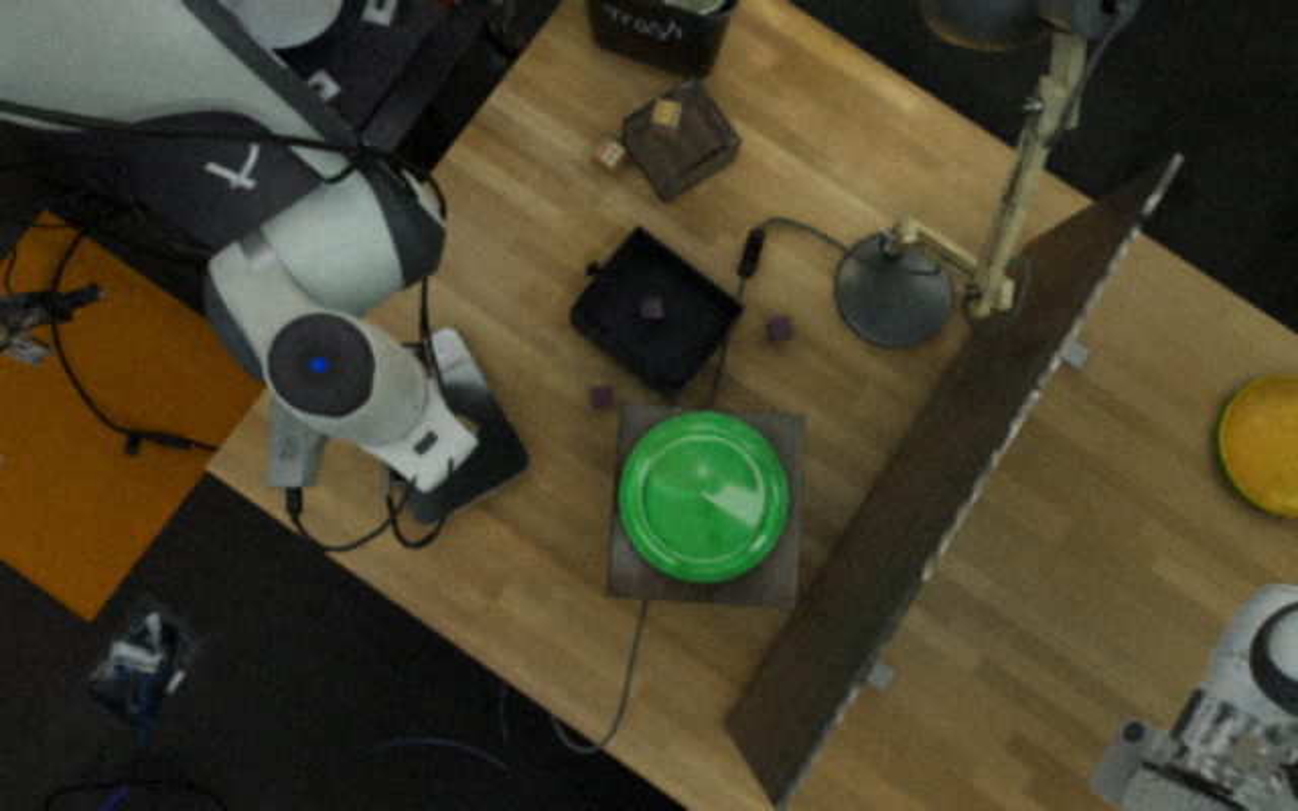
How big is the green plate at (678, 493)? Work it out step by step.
Real span ≈ 17.3 cm
Edges: (665, 421), (741, 573)
Apparent span = √((741 - 665)² + (573 - 421)²) = 170 px
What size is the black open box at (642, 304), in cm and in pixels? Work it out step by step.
Real span ≈ 18.5 cm
Edges: (588, 263), (709, 356)
Apparent span = √((709 - 588)² + (356 - 263)²) = 153 px
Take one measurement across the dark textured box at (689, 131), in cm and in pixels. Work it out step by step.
Real span ≈ 12.2 cm
Edges: (638, 166), (721, 111)
Apparent span = √((721 - 638)² + (166 - 111)²) = 100 px
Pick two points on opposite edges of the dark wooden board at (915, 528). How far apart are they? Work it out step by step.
Real span ≈ 71.0 cm
Edges: (757, 780), (1140, 174)
Apparent span = √((1140 - 757)² + (780 - 174)²) = 717 px
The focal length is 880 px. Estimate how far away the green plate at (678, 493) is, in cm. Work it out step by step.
Distance = focal length · real span / apparent span = 880 · 17.3 / 170 = 89.6 cm
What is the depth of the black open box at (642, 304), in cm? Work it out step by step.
Distance = focal length · real span / apparent span = 880 · 18.5 / 153 = 106.4 cm
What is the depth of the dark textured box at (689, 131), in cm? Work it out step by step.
Distance = focal length · real span / apparent span = 880 · 12.2 / 100 = 107.4 cm
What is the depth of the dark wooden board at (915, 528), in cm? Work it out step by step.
Distance = focal length · real span / apparent span = 880 · 71.0 / 717 = 87.1 cm
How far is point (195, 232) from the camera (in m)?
1.03
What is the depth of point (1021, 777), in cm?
103.0
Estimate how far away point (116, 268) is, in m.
1.79
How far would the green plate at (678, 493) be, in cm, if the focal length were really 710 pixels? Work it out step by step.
Distance = focal length · real span / apparent span = 710 · 17.3 / 170 = 72.3 cm
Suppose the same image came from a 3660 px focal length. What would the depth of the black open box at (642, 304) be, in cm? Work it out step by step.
Distance = focal length · real span / apparent span = 3660 · 18.5 / 153 = 442.5 cm
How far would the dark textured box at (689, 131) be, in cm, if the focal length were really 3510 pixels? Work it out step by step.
Distance = focal length · real span / apparent span = 3510 · 12.2 / 100 = 428.2 cm
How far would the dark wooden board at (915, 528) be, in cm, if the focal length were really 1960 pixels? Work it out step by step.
Distance = focal length · real span / apparent span = 1960 · 71.0 / 717 = 194.1 cm
